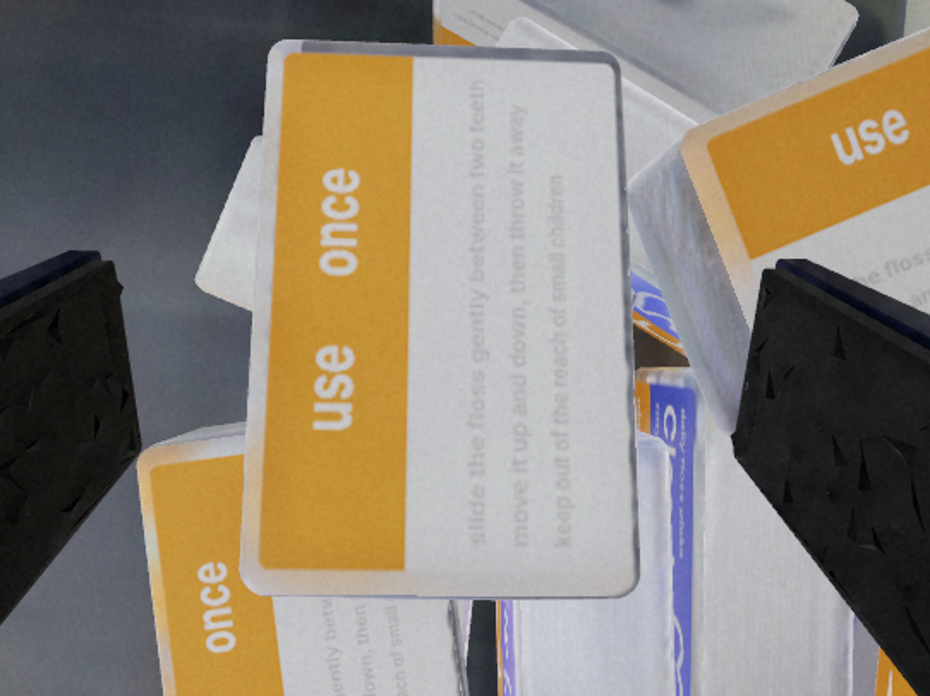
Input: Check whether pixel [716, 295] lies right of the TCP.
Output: Yes.
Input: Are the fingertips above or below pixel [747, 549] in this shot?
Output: Above.
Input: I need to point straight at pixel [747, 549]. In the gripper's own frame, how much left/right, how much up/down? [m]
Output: Right 0.063 m and down 0.058 m.
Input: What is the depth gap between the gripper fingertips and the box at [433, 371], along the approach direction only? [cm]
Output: 1.4 cm.
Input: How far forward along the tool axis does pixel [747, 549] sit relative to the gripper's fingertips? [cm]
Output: 4.2 cm.
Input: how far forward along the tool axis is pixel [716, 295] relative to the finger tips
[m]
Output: 0.033 m.
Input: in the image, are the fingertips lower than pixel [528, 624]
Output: No.
